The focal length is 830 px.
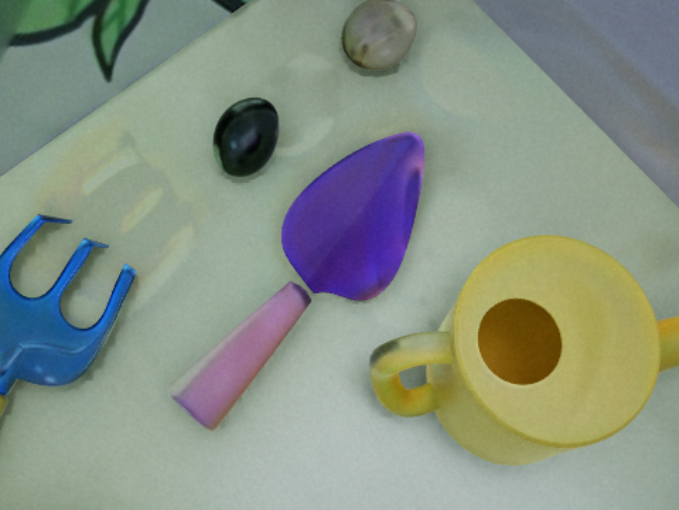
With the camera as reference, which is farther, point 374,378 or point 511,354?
point 511,354

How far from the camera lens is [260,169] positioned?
509 millimetres

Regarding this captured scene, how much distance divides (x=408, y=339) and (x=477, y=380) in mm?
39

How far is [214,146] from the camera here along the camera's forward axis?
503mm

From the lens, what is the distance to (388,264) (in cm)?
49.0

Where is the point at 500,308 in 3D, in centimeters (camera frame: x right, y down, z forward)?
(9.5, 3.1, 49.0)

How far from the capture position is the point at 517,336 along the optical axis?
1.592ft

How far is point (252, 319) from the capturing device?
0.471 meters

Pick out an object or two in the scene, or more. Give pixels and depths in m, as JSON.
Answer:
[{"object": "black stone", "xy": [245, 157], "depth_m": 0.496}, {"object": "trowel", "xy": [345, 258], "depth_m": 0.497}, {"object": "blue rake", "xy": [21, 332], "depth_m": 0.465}, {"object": "yellow watering can", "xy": [584, 377], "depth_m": 0.367}]

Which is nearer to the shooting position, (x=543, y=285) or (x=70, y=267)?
(x=543, y=285)

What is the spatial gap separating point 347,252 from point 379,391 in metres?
0.098

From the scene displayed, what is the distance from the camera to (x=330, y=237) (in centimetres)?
50.2

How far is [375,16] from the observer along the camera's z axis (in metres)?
0.530

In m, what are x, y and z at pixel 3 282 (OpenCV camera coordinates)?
(-0.189, 0.016, 0.473)

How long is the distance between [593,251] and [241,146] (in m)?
0.217

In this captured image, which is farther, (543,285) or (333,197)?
(333,197)

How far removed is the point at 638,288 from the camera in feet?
1.244

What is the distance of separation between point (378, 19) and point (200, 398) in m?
0.261
